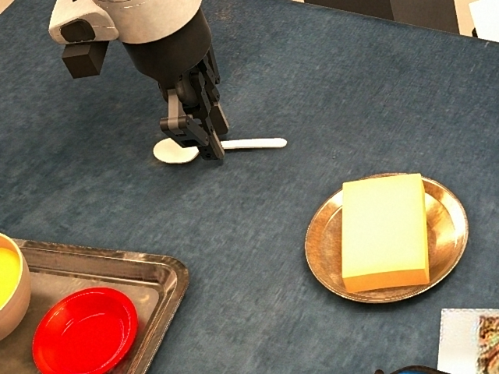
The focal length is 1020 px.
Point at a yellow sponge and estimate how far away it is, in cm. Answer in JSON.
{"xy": [392, 206], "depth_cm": 85.7}
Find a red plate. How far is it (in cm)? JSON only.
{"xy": [105, 331], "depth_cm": 89.2}
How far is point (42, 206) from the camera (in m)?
1.027
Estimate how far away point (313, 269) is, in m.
0.856
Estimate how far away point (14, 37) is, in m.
1.238
